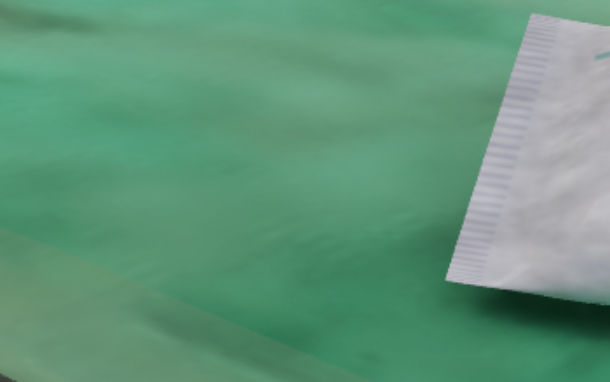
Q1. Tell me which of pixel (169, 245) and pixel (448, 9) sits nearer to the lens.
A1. Going with pixel (169, 245).

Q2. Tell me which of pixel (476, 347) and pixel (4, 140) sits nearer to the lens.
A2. Going with pixel (476, 347).

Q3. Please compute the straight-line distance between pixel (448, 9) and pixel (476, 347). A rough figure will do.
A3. Close to 15 centimetres.

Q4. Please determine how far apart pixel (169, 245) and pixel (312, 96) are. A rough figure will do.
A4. ~7 centimetres

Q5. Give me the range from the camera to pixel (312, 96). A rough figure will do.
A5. 37 centimetres, roughly.

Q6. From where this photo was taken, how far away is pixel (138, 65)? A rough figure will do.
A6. 38 centimetres.

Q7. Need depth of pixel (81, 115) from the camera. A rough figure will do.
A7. Maybe 36 centimetres.

